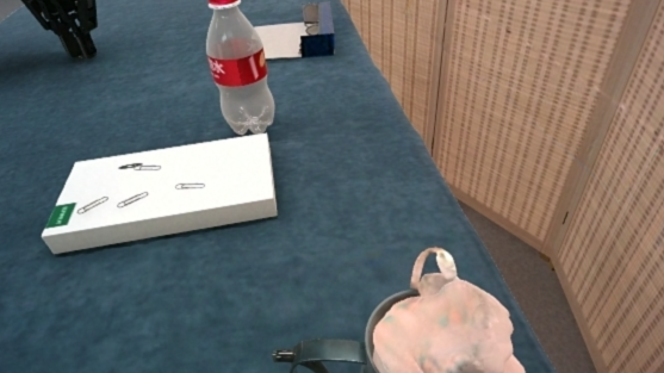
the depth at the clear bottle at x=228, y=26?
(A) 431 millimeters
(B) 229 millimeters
A
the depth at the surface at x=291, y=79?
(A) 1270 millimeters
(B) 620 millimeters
B
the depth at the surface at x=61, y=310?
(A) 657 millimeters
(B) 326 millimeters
B
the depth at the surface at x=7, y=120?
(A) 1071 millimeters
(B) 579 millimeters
B
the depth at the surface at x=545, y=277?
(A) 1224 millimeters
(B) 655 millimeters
A
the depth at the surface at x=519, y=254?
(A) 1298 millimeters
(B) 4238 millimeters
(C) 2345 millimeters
A
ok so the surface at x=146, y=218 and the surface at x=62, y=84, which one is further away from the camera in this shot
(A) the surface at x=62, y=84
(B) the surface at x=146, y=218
A
